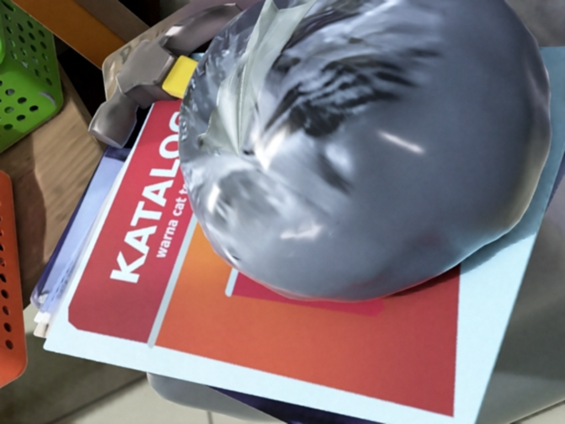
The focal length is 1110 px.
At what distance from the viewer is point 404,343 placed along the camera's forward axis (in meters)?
0.54

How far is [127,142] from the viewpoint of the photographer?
28.97 inches

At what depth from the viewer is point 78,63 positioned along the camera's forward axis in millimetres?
1333

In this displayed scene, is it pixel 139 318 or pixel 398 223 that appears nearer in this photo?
pixel 398 223

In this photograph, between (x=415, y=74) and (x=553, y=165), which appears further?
(x=553, y=165)

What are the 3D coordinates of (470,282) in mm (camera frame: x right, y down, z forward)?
(91, 34, 539)

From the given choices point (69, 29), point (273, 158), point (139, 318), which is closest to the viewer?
point (273, 158)

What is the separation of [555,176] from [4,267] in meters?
0.48

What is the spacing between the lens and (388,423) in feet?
1.73

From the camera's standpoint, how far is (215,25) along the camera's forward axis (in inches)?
27.80

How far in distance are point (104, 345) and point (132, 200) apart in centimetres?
9.7

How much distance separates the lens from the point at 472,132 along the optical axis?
465mm

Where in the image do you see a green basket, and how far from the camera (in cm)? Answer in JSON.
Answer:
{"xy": [21, 79], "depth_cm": 90.7}

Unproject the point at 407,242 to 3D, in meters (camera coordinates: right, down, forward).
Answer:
(0.056, 0.013, 0.498)

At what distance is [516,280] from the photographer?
52.7 cm

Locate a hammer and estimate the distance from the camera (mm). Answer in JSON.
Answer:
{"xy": [139, 81], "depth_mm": 704}

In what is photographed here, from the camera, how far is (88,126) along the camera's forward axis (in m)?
0.92

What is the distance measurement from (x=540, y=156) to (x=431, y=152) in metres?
0.06

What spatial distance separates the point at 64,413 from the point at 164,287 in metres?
0.52
